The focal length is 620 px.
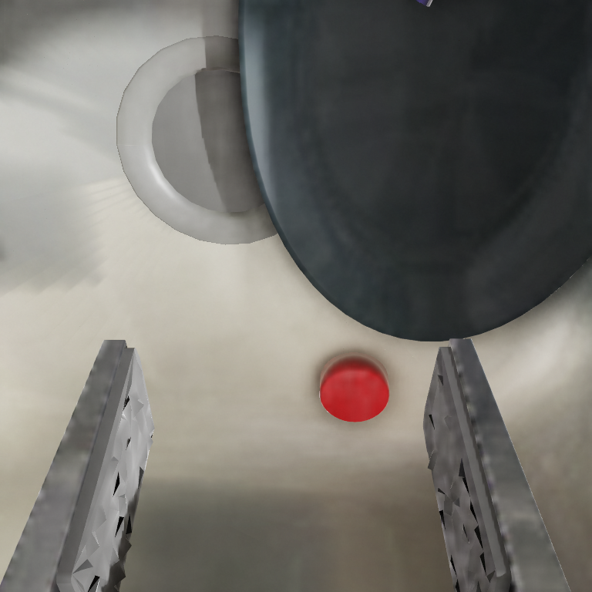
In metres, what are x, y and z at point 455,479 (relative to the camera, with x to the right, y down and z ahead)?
(0.026, 0.030, 0.101)

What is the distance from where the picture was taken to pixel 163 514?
0.30 meters

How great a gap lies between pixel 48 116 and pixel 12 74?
0.02 m

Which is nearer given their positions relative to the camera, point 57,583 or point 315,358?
point 57,583

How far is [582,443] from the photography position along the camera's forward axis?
283mm

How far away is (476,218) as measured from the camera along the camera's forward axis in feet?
0.85

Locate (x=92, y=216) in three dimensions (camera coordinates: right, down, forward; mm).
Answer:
(-90, -35, 275)

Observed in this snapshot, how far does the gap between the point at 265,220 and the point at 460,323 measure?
9.7 centimetres

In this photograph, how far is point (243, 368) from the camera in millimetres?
313

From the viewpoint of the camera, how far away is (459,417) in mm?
102

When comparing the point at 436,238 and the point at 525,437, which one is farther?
the point at 525,437

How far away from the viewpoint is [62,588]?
0.08 meters

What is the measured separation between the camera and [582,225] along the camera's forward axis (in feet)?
0.81

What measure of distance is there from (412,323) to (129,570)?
0.17 m

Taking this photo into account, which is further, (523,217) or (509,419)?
(509,419)

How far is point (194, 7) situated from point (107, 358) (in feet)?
0.54

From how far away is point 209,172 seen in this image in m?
0.27
